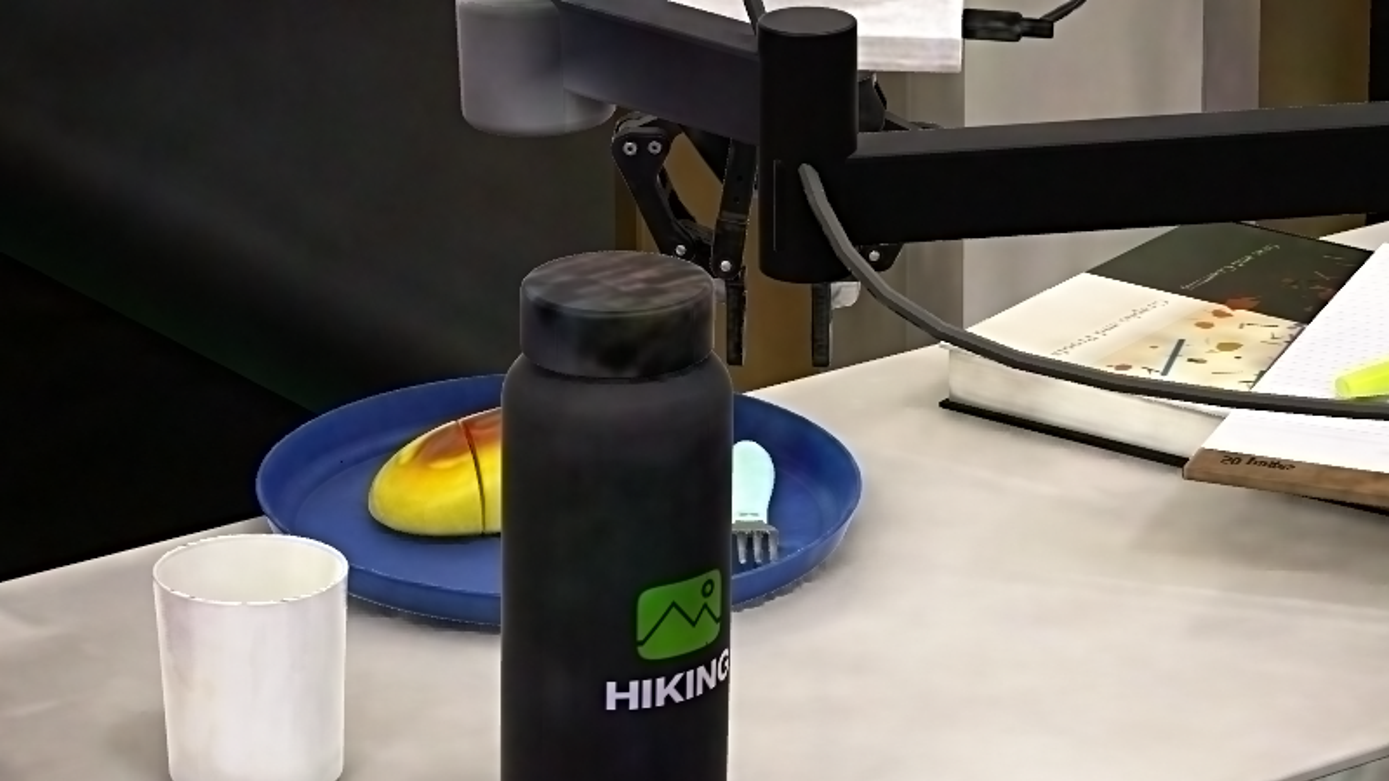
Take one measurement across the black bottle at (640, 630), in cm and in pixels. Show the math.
Physical size ≈ 8.1 cm
Opposite edges: (500, 630), (730, 631)
Size in pixels = √((730 - 500)² + (631 - 630)²) = 230 px
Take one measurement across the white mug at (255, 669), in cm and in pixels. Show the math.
Physical size ≈ 6.7 cm
Opposite edges: (162, 669), (343, 669)
Size in pixels = 343 - 162 = 181 px
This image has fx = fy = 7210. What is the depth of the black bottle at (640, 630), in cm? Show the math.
Distance from the camera = focal length · physical size / size in pixels = 7210 · 8.1 / 230 = 253.9 cm
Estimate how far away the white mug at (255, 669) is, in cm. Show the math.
Distance from the camera = focal length · physical size / size in pixels = 7210 · 6.7 / 181 = 266.9 cm
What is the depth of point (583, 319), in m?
2.495
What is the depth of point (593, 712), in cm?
253.9
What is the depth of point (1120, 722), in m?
2.741
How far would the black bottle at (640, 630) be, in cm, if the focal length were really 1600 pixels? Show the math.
Distance from the camera = focal length · physical size / size in pixels = 1600 · 8.1 / 230 = 56.3 cm
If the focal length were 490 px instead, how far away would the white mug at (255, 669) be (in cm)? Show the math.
Distance from the camera = focal length · physical size / size in pixels = 490 · 6.7 / 181 = 18.1 cm
